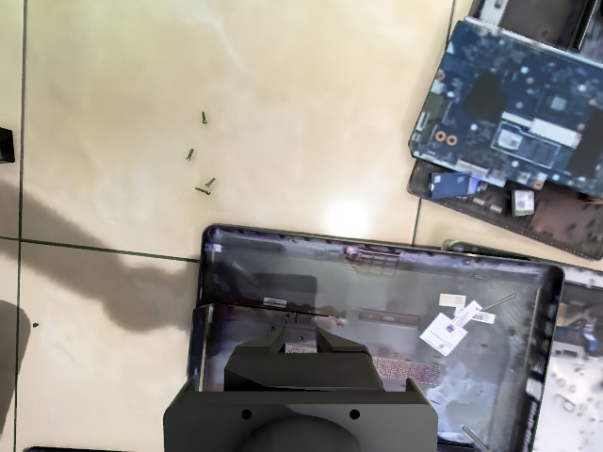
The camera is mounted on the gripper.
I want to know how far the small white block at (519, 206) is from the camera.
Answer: Around 21.3 cm.
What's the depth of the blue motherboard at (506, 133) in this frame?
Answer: Around 20.3 cm.
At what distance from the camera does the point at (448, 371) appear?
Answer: Around 21.9 cm.
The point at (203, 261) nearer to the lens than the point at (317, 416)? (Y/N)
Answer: N.
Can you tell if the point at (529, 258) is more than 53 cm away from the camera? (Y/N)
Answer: N.
